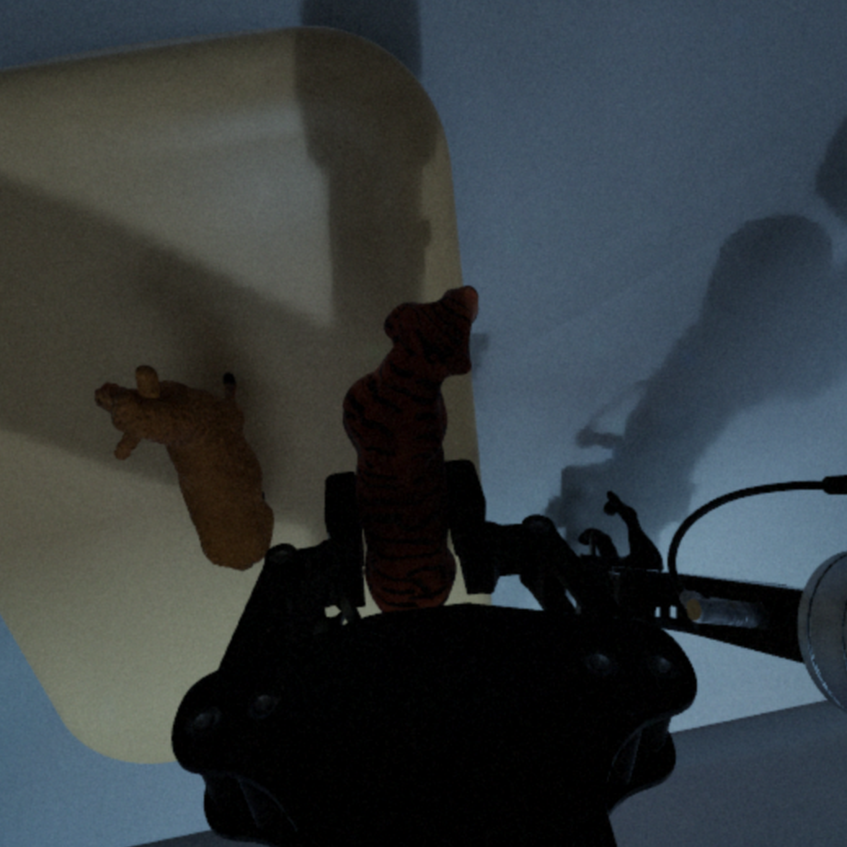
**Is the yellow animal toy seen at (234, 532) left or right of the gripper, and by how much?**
left: 5.5 cm

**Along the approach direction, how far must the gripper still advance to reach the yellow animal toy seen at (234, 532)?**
roughly 3.1 cm

